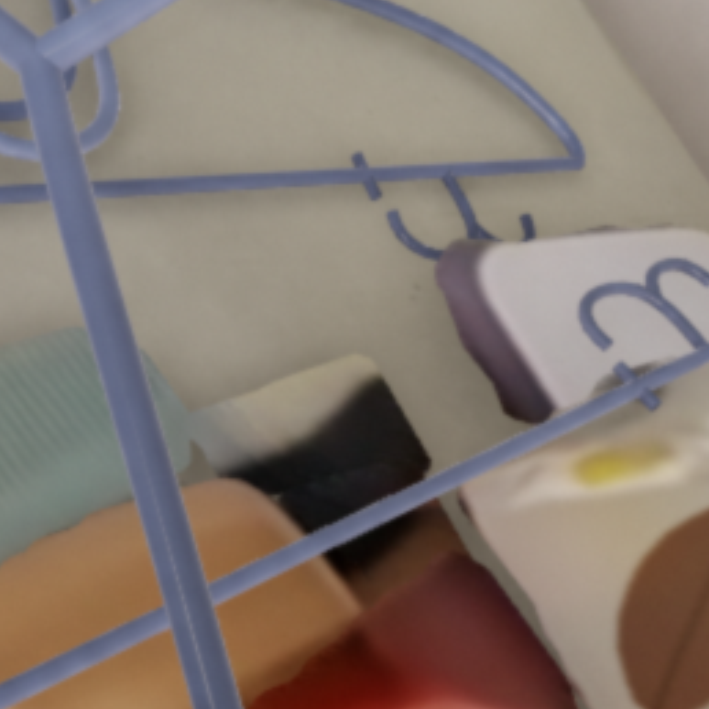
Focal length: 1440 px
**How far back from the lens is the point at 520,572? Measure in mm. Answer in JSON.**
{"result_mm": 348}

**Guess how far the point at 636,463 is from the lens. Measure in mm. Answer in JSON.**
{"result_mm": 373}

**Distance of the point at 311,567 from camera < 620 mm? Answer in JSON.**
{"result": true}

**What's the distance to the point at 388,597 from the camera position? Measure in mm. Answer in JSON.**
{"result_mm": 316}

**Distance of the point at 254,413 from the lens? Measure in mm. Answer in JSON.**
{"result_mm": 349}

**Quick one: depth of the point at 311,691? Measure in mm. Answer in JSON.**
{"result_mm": 296}

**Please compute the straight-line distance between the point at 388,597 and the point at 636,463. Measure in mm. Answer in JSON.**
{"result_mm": 89}

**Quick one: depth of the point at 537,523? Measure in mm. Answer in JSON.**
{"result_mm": 356}

